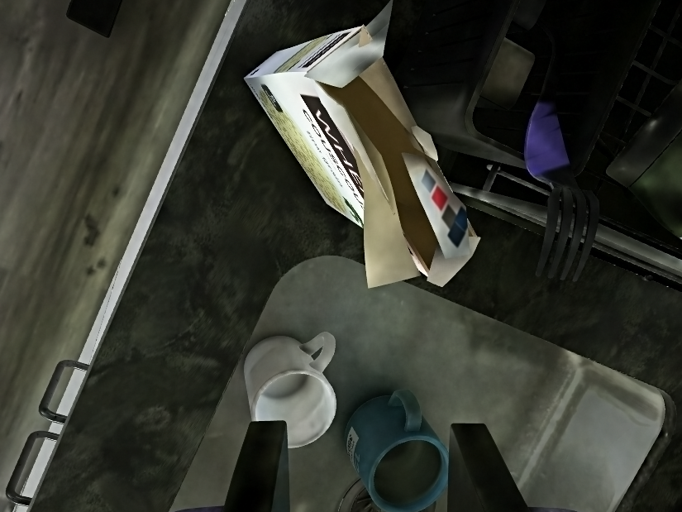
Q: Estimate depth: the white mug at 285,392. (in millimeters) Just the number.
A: 579
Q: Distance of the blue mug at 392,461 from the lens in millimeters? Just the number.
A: 620
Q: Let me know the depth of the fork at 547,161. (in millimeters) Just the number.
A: 249
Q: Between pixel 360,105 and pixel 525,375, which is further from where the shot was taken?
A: pixel 525,375
